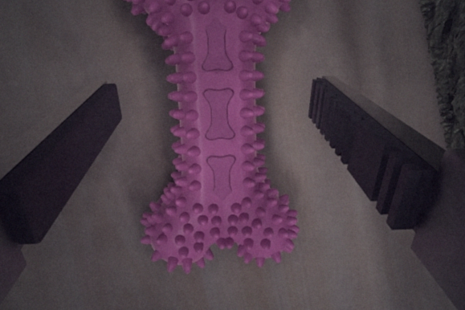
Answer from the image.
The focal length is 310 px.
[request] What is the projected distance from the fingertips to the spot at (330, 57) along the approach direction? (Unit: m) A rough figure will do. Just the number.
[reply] 0.04
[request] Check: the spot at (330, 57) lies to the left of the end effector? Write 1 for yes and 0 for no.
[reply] 0
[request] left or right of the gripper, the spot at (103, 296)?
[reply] left
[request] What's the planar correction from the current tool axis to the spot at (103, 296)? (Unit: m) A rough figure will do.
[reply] left 0.05, down 0.10
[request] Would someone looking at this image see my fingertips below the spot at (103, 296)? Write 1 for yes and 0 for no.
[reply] 0
